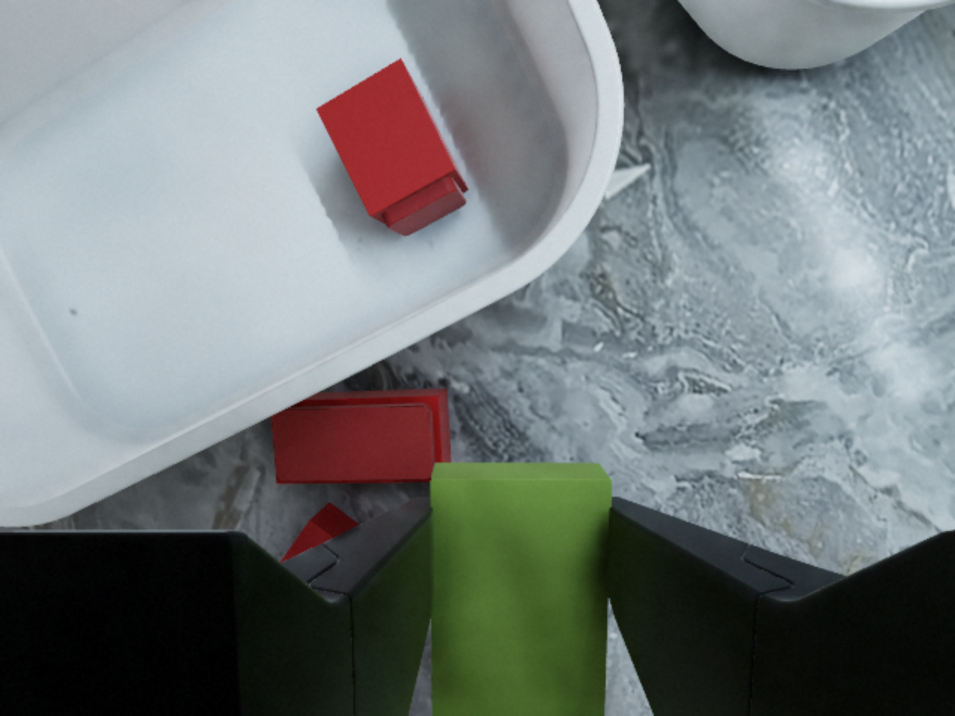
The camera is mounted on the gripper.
To aim at the red toy brick at <397, 194>, must I shift up or down in what my camera sees?

up

Distance the end effector must still advance to come level with the red toy brick at <397, 194>? Use metres. Round it. Just the number.

0.08

Would lining up on the red toy brick at <397, 194> mean heading right?

No.

